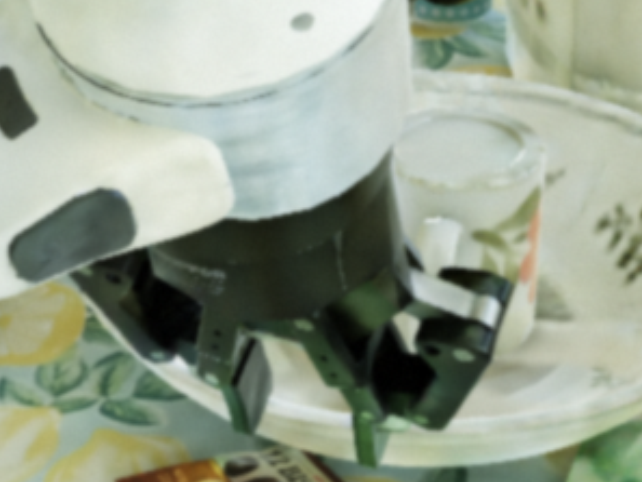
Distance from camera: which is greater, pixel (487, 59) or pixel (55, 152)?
Pixel (487, 59).
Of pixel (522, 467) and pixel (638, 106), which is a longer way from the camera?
Pixel (638, 106).
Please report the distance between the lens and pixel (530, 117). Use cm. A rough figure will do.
93 cm.
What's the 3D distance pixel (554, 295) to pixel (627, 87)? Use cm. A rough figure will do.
15 cm.
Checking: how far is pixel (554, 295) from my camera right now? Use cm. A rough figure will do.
86 cm.
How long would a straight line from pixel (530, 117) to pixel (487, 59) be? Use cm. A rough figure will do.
21 cm.
